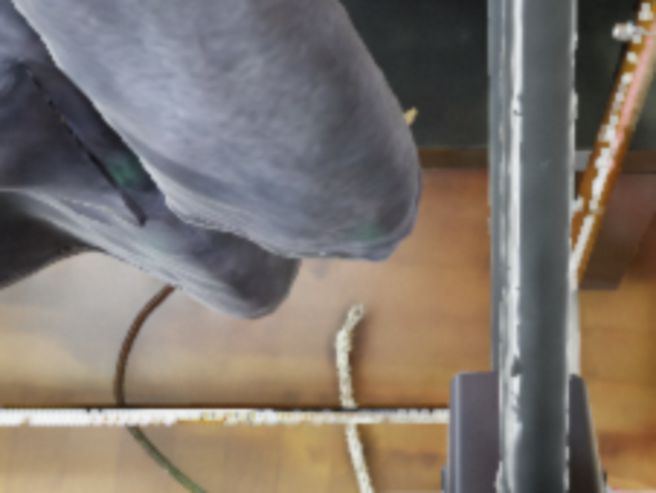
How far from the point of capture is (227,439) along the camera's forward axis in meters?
1.585

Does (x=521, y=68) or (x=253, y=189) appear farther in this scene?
(x=253, y=189)

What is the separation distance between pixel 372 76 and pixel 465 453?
0.403 m

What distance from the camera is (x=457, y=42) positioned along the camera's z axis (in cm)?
119.1

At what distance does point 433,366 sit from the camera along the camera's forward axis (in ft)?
5.213

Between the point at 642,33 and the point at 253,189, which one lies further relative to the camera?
the point at 642,33

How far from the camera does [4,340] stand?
5.334 feet

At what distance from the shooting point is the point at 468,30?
119.3cm

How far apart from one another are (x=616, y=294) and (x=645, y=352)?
2.59 inches

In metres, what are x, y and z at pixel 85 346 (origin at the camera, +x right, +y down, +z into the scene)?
(-0.241, 0.100, 1.619)

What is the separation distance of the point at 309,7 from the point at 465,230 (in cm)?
111.8

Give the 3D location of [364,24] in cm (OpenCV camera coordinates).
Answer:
(2.7, -16.5, 120.0)

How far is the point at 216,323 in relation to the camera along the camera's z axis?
1.615 m

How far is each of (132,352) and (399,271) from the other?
0.279 metres

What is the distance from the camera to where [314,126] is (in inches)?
22.40

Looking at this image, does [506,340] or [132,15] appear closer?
[506,340]

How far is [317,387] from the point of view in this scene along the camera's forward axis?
159.2cm
